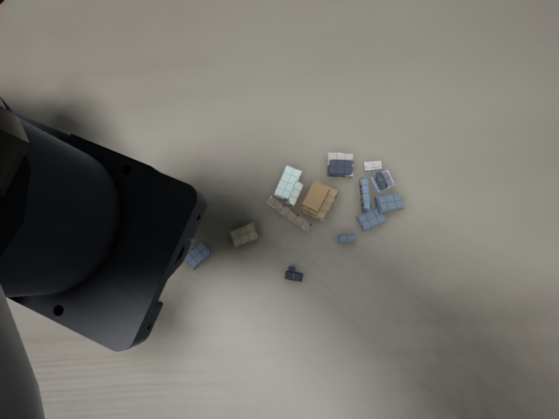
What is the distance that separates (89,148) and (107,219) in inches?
1.34

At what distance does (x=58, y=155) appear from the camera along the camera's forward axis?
11.3 cm

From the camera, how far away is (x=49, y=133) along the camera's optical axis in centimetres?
14.9

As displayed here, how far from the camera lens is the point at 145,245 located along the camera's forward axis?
13.7 centimetres

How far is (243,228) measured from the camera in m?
0.351

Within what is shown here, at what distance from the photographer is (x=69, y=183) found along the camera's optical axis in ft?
0.369

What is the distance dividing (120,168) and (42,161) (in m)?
0.040

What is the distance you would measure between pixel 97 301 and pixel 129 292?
0.012m

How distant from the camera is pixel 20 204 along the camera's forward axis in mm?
96

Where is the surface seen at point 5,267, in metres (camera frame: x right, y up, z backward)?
(-0.071, -0.015, -0.097)

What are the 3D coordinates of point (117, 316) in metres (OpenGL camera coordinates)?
(-0.058, -0.038, -0.134)

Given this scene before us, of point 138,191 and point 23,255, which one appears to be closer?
point 23,255

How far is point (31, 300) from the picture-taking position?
5.44 inches

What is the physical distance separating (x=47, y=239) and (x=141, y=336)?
0.052 metres

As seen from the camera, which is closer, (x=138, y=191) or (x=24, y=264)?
(x=24, y=264)

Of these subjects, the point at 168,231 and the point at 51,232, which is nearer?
the point at 51,232

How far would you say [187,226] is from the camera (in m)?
0.139
